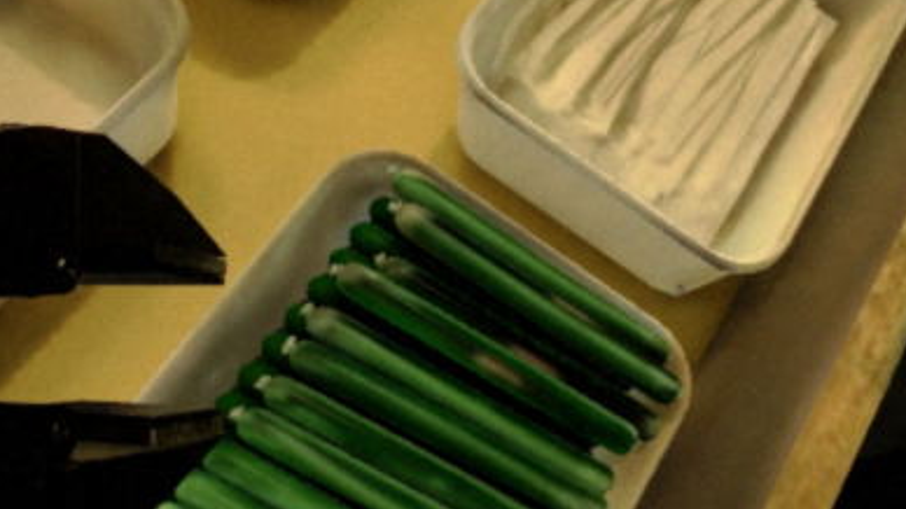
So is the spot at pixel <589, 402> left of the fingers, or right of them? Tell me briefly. Right, judging by the image.
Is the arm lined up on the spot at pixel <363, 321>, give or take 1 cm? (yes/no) no
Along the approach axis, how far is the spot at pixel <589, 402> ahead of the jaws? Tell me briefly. Close to 16.5 cm.
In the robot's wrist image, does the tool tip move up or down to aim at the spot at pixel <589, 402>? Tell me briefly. Down.
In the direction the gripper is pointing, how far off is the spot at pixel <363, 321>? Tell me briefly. 15.5 cm.
